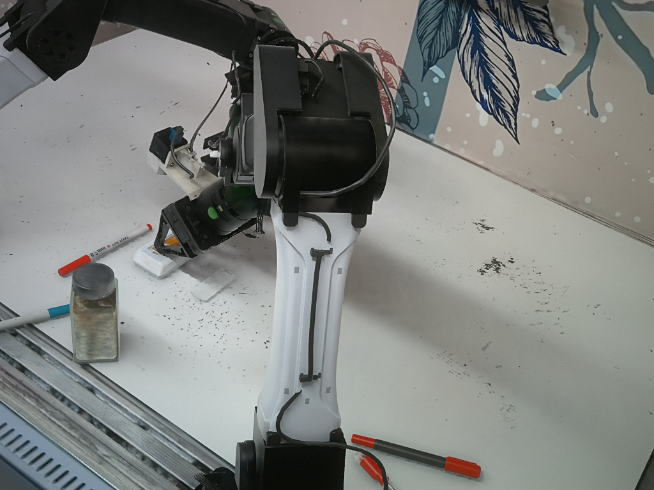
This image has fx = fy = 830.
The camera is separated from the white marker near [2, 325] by 92 centimeters.
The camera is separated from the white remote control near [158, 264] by 102 centimeters.
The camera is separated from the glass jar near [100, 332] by 88 centimeters.
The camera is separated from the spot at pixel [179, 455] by 83 centimeters.
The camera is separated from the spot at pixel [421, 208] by 123 centimeters.
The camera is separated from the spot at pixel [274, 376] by 66 centimeters.
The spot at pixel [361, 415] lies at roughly 91 centimeters from the camera.
